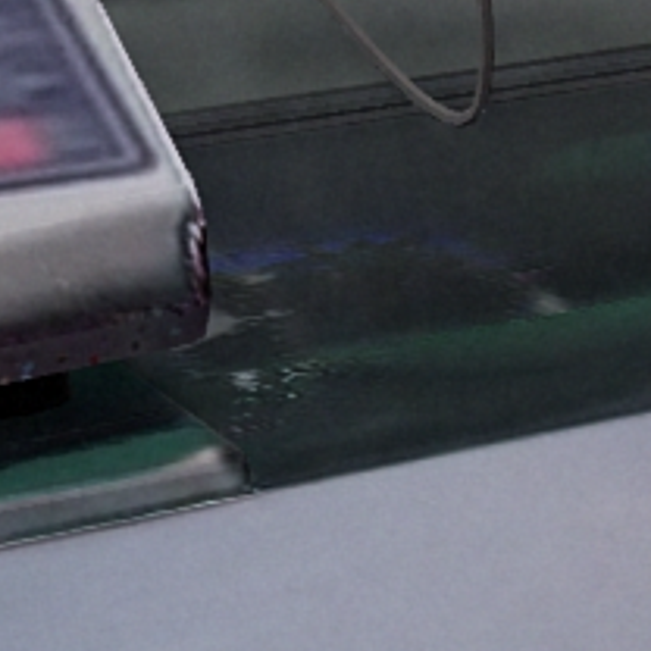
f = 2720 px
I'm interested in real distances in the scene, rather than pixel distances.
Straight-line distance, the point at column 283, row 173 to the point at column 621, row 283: 23 centimeters.
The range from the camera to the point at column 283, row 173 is 101 centimeters.
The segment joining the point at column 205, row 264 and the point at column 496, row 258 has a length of 30 centimeters.
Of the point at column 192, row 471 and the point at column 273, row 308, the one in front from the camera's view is the point at column 192, row 471.
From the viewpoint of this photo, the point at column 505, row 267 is 83 centimeters away.
